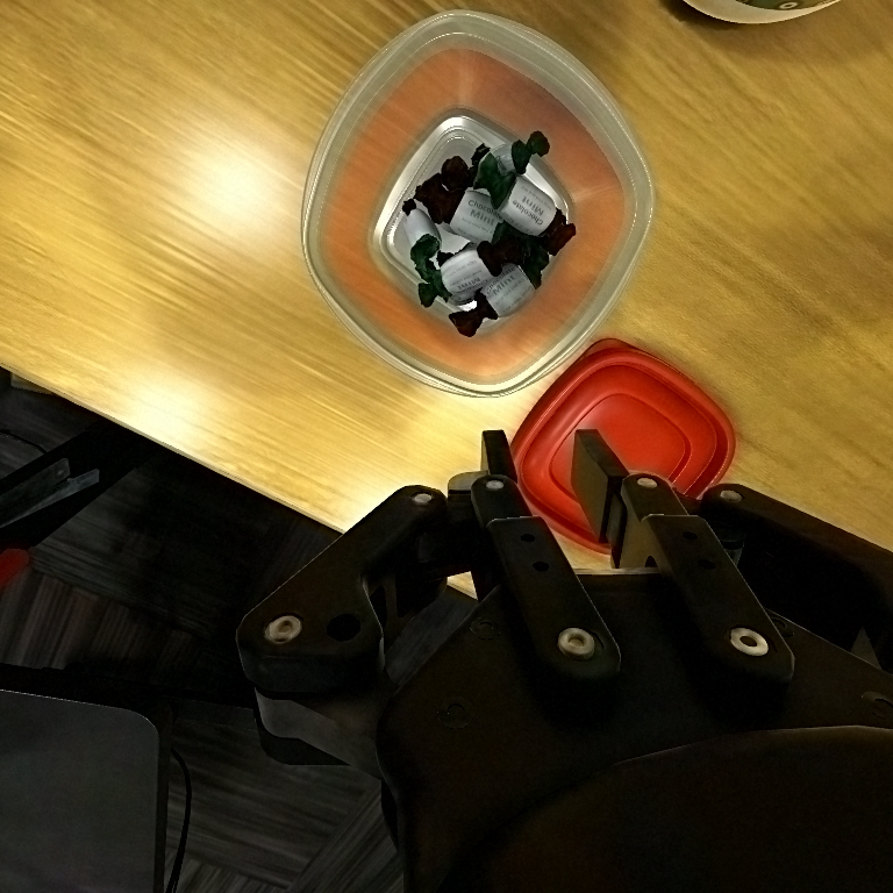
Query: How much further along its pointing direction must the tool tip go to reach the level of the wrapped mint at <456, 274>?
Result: 8.0 centimetres.
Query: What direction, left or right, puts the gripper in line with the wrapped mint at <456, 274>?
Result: Left.
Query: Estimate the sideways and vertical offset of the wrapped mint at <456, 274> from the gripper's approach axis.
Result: Left: 2.6 centimetres / up: 5.1 centimetres.
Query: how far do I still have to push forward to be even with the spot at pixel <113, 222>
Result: 11.6 centimetres.
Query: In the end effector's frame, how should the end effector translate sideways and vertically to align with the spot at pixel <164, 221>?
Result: Left: 16.8 centimetres / up: 7.3 centimetres.
